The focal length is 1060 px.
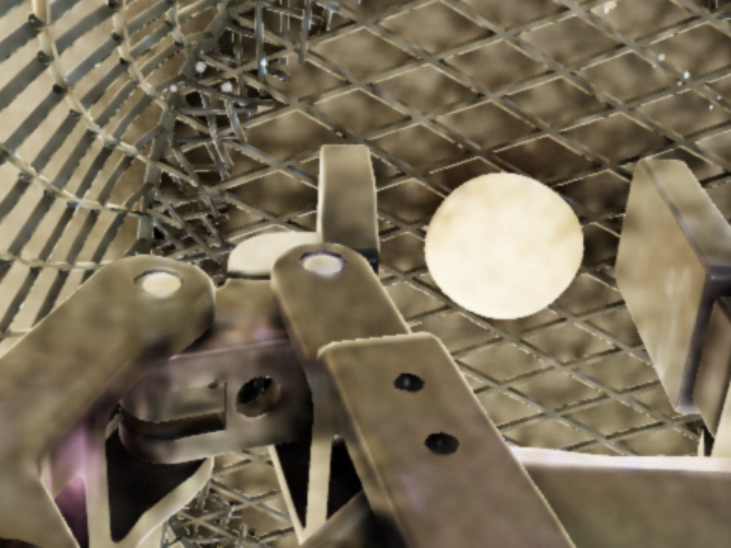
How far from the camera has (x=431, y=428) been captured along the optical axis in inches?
3.62

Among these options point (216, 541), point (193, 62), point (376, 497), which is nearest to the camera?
point (376, 497)

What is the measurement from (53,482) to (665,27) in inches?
4.42

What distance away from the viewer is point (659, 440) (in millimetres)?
196

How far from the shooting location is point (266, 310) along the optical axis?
0.411 ft

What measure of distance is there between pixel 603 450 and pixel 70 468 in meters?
0.12

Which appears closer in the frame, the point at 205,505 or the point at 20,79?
the point at 20,79

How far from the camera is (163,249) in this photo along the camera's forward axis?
0.17 meters

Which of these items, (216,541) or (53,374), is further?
(216,541)

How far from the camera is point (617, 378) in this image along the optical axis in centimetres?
19.0

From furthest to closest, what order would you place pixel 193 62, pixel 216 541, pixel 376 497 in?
pixel 216 541, pixel 193 62, pixel 376 497

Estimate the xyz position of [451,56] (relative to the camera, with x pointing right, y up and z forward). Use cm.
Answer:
(1.3, 3.3, 16.1)

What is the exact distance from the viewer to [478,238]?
16.5 centimetres

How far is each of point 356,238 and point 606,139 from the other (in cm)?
5.5

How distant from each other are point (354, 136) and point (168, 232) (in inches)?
1.35

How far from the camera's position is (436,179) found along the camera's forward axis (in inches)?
6.81

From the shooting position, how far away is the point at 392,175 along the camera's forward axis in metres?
0.17

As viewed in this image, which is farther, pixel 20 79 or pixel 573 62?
pixel 573 62

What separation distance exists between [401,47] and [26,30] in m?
0.08

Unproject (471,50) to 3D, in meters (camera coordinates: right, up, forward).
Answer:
(0.016, 0.034, 0.161)

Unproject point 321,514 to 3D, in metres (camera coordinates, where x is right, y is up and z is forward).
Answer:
(-0.004, -0.024, 0.109)

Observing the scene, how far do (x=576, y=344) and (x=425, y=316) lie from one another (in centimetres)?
2.8

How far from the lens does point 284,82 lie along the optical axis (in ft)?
0.54
